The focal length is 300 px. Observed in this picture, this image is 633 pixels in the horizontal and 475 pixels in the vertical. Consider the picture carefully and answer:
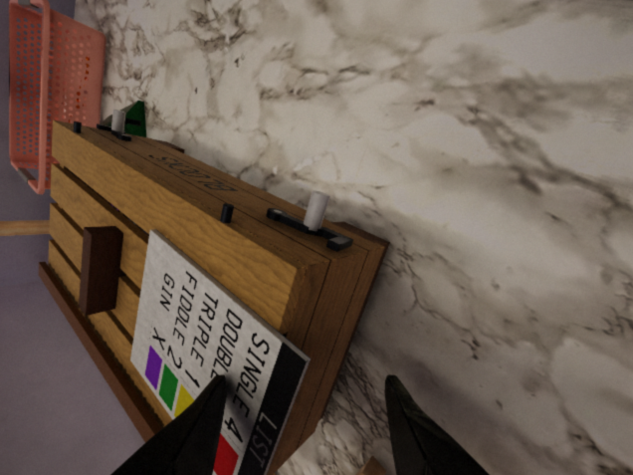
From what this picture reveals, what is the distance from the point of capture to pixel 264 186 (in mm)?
320

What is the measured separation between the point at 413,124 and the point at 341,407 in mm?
256

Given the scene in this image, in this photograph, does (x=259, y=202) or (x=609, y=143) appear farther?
(x=259, y=202)

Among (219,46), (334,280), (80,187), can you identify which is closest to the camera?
(334,280)

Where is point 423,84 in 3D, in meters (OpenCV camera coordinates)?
(0.078, -0.112, 0.219)

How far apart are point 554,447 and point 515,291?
100mm

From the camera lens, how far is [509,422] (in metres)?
0.20

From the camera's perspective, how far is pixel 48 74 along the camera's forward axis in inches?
17.99

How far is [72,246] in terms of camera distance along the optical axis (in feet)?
1.04

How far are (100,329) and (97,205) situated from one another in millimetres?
118

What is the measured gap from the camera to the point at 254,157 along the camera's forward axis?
326 mm

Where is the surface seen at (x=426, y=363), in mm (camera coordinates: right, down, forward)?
(85, 98, 233)

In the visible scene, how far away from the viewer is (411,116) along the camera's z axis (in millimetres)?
226

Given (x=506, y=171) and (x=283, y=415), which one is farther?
(x=506, y=171)

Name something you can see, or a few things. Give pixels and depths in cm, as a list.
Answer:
- crate (322,321): 18.9 cm
- pink basket (64,28): 45.7 cm

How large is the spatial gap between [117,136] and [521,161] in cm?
37.3

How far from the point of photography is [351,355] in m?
0.27

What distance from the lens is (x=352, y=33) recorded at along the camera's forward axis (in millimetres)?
248
